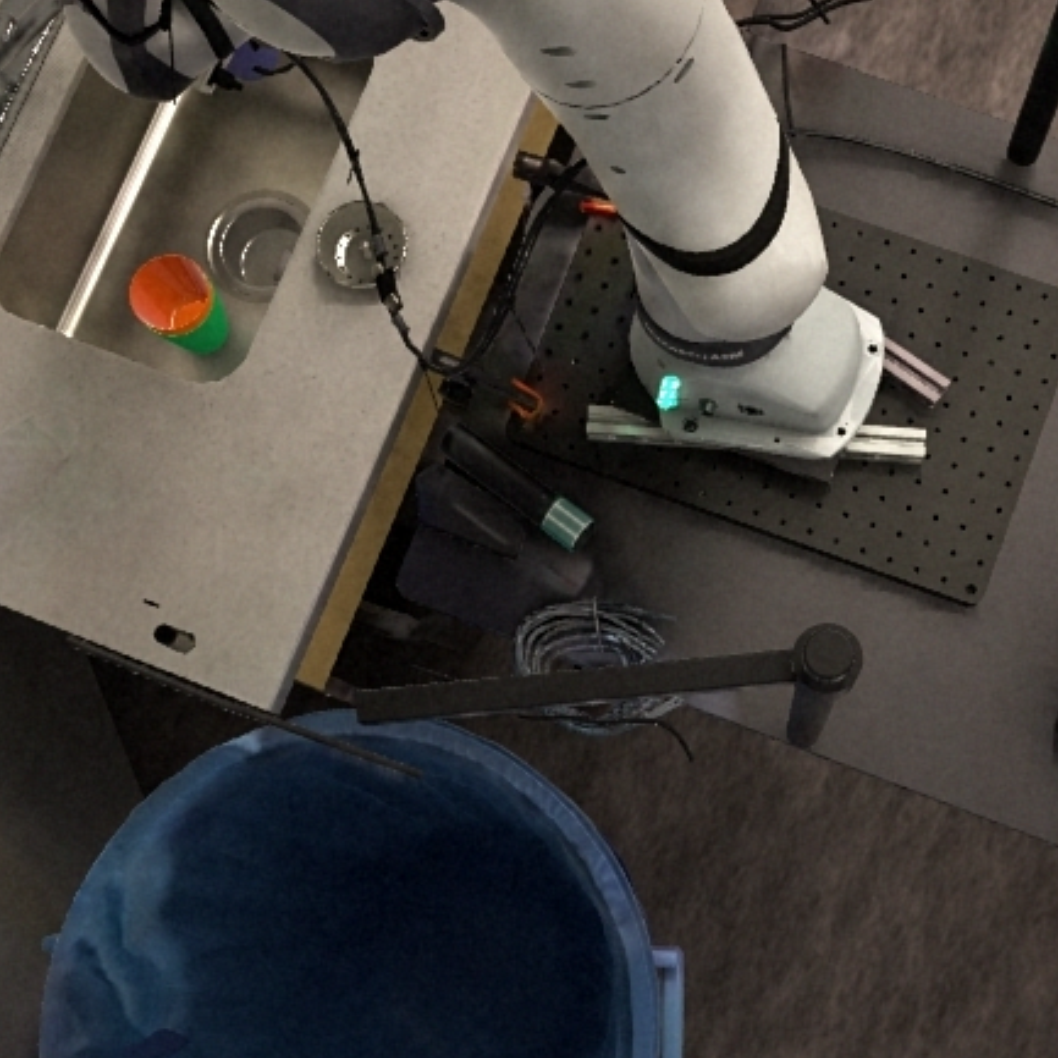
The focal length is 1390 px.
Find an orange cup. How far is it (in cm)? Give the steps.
Pixel: (169, 279)
Edges: (144, 322), (200, 266)
Size in pixels = √((200 − 144)² + (322 − 266)²) = 79 px
Actual size ≈ 7.9 cm
Distance = focal length × actual size / size in pixels = 1390 × 7.9 / 79 = 139.0 cm
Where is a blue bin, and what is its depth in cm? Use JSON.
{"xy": [357, 946], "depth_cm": 186.0}
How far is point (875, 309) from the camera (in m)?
1.232
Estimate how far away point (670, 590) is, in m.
1.260
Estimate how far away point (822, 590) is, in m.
1.256
